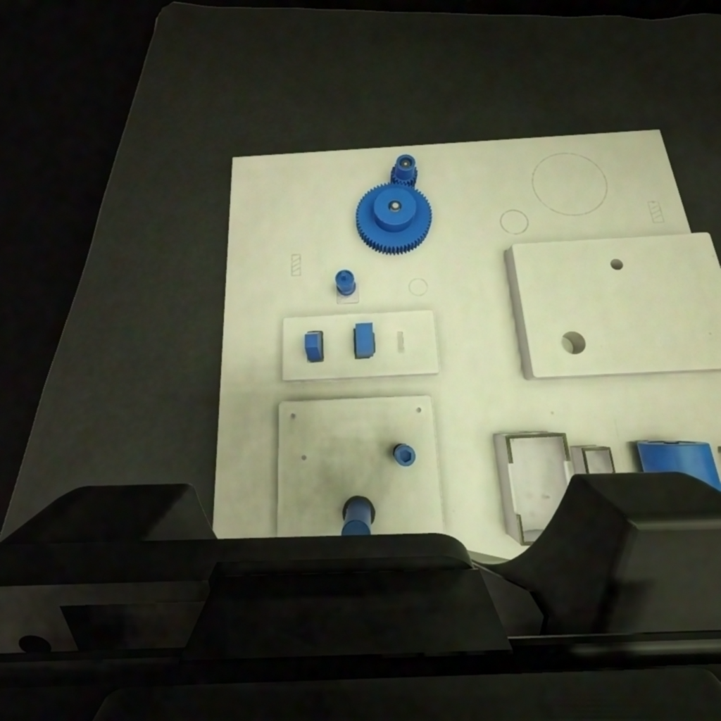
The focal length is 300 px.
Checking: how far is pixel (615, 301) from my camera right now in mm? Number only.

219

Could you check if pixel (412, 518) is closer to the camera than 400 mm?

Yes.

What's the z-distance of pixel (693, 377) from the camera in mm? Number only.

220

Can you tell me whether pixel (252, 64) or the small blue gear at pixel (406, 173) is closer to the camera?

small blue gear at pixel (406, 173)

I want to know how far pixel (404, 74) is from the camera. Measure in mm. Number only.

295

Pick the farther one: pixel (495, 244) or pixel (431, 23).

pixel (431, 23)

